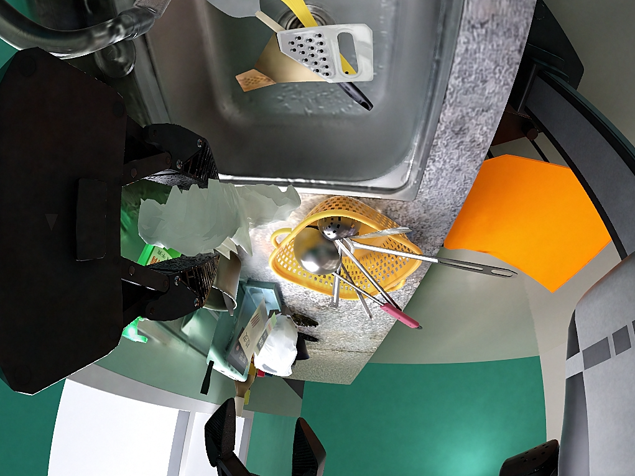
Verify: the teal container seen at x=269, y=327 has smaller depth from the camera than the pink handled steel ladle seen at x=315, y=246. Reply YES or NO.
Answer:
NO
Which is closer to the camera if you compare the crumpled pale wad seen at x=190, y=221 and the yellow basket seen at x=380, y=220?
Answer:
the crumpled pale wad
Please compute the straight-line distance between the grater seen at x=300, y=53 and the yellow basket seen at x=380, y=220.
Answer:
0.300 m
Estimate how far the pink handled steel ladle seen at x=315, y=246 lies from the teal container seen at x=269, y=327 in the physical scene.
Answer:
0.397 m
what depth is point x=407, y=173 at
Answer:
0.398 m
